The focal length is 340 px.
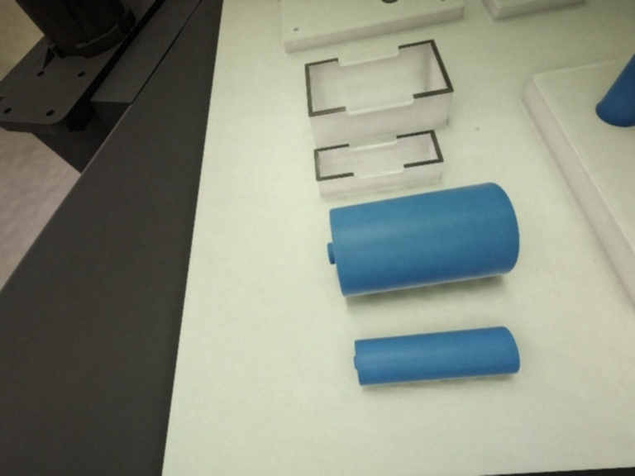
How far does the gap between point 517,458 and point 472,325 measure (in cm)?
4.0

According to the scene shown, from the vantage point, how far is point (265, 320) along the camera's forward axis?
134mm

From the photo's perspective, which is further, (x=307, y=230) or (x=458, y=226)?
(x=307, y=230)

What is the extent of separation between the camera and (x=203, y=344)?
0.437 feet

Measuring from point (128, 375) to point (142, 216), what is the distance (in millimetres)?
81

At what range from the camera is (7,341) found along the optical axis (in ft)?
0.518

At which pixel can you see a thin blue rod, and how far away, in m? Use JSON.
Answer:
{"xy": [493, 348], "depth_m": 0.103}

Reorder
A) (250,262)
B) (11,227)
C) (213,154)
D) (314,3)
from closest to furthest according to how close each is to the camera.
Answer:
(250,262)
(213,154)
(314,3)
(11,227)

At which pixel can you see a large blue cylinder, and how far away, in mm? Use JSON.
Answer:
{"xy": [451, 249], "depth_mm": 105}

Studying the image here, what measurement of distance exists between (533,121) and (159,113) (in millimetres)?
216

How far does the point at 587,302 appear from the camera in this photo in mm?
118

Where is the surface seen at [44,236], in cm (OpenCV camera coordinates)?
(-15.2, -0.1, 18.7)

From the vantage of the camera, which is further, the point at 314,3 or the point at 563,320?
the point at 314,3

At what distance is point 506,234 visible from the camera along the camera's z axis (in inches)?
4.06

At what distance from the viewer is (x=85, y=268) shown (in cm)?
16.9

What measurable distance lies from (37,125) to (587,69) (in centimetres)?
32.1

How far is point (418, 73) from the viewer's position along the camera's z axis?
17.7 centimetres

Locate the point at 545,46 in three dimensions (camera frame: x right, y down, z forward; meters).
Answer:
(0.123, -0.103, 0.181)

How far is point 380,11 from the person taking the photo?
20.6 cm
